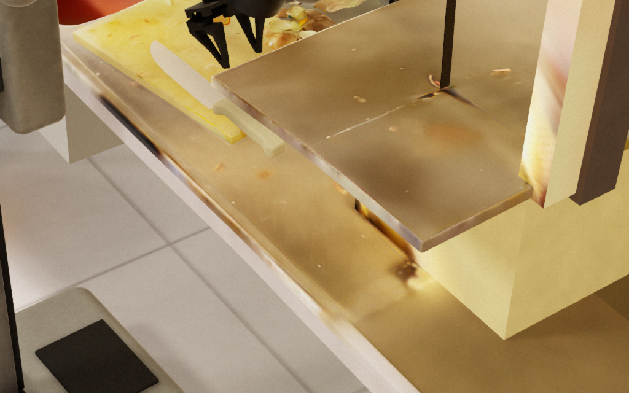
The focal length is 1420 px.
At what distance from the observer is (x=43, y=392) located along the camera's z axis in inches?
102.25

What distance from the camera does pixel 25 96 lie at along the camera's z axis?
6.826ft

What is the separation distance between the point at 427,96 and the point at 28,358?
3.966 feet

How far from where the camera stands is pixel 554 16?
149.0 cm

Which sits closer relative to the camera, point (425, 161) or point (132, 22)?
point (425, 161)

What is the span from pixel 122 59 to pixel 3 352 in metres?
0.54

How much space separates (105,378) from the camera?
8.597 ft

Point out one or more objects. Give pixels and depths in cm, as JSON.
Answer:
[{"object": "vegetable peel", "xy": [277, 24], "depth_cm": 237.4}]

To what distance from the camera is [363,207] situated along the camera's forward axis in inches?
79.91

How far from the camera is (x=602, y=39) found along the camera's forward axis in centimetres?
150.7

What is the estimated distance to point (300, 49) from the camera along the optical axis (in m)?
1.84

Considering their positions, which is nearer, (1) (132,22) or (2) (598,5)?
(2) (598,5)

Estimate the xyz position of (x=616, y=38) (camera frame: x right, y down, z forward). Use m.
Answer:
(0.319, -0.167, 1.505)

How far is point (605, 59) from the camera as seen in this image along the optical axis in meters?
1.53

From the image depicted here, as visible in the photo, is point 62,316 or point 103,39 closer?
point 103,39

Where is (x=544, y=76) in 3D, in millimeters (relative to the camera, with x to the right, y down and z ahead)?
(249, -130, 1537)

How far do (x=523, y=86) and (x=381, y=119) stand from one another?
7.74 inches

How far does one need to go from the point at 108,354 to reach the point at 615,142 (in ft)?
4.35
